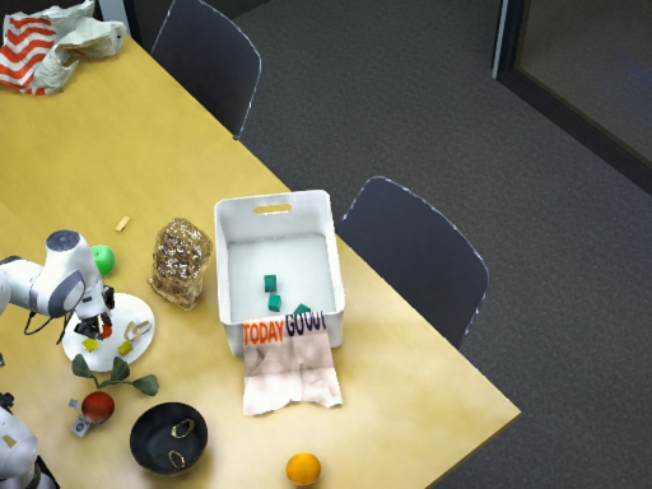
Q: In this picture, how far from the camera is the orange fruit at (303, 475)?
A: About 203 cm.
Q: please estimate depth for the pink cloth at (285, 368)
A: About 222 cm.
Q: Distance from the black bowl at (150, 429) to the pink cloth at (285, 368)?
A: About 34 cm.
